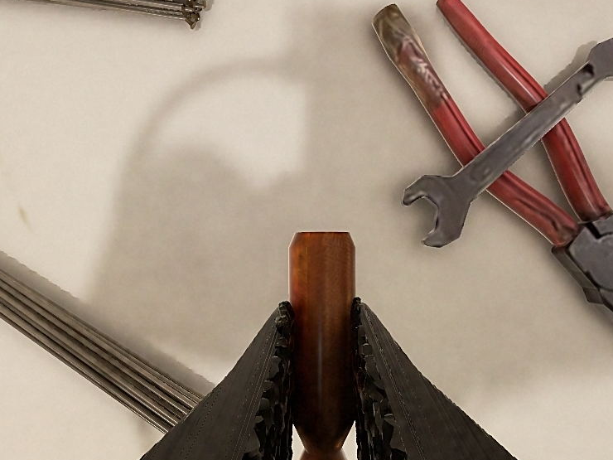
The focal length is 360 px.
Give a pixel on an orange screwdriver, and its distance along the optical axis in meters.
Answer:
(318, 315), 0.086 meters

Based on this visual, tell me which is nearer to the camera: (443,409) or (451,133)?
(443,409)

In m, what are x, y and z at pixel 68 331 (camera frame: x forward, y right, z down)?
(0.156, -0.098, 0.041)

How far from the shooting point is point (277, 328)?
78mm

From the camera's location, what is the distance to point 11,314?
153 mm

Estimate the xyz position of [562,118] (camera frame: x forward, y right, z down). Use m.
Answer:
(0.162, 0.120, -0.052)

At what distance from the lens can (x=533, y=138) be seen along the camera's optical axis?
15.8 centimetres

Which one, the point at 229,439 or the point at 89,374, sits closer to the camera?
the point at 229,439

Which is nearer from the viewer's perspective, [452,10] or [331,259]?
[331,259]

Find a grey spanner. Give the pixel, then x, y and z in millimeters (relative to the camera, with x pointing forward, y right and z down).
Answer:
[500, 156], at (158, 87, -34)

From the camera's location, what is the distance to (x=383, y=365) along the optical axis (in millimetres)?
64

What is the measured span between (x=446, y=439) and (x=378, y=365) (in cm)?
1.8

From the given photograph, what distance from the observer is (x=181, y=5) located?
16.0 centimetres

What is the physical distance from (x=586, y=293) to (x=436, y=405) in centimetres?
16.5

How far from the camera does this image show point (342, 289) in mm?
88

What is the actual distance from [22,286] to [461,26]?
0.754 ft

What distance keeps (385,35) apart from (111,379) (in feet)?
0.626

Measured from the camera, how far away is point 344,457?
0.302ft

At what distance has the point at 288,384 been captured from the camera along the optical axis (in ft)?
0.256
